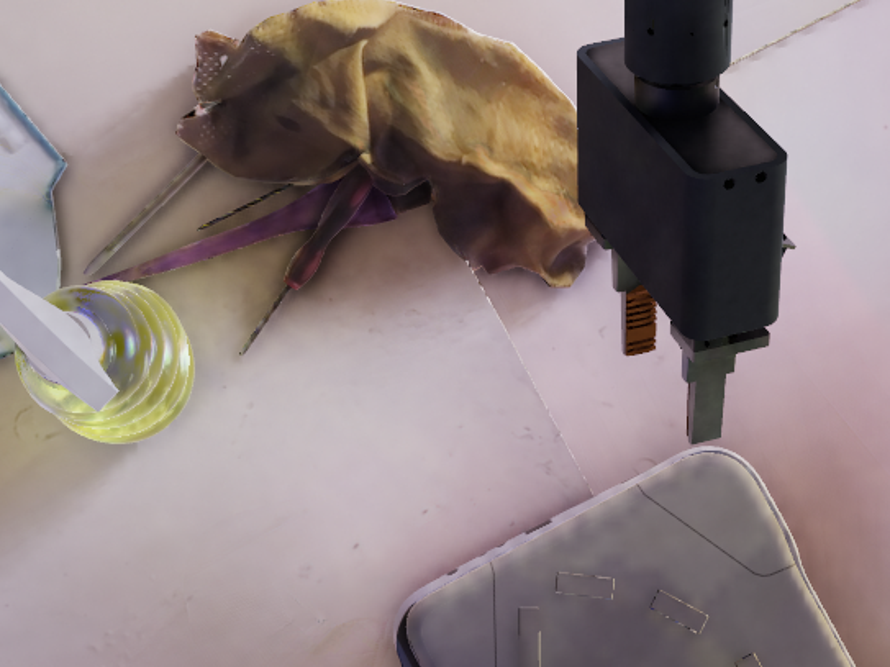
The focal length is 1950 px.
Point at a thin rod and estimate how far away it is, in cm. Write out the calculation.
Location: (169, 187)
Opposite edges: (84, 275), (203, 155)
Apparent size = sqrt((203 - 84)**2 + (275 - 155)**2) = 169 px
Actual size ~ 9.1 cm
Distance from the camera = focal length * actual size / apparent size = 1950 * 9.1 / 169 = 105.0 cm
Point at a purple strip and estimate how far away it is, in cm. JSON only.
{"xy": [282, 220], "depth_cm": 105.3}
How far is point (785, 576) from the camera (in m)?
0.998
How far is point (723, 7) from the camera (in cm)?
83.2
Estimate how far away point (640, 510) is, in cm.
100.1
